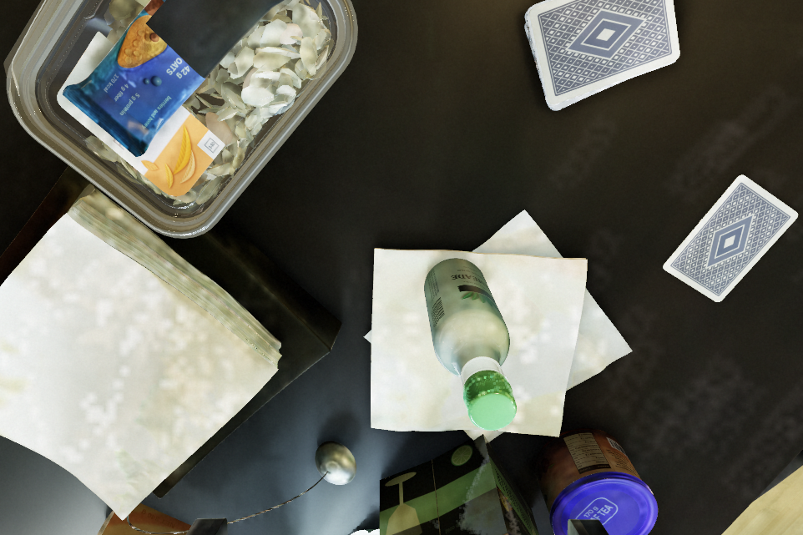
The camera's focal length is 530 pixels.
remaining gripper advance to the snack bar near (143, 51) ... 15.4 cm
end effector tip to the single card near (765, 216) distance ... 40.4 cm
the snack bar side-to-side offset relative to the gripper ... 13.5 cm left
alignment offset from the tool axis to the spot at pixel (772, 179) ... 28.6 cm right, 11.9 cm up
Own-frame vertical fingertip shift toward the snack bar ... Up
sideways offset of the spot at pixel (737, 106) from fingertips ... 24.6 cm right
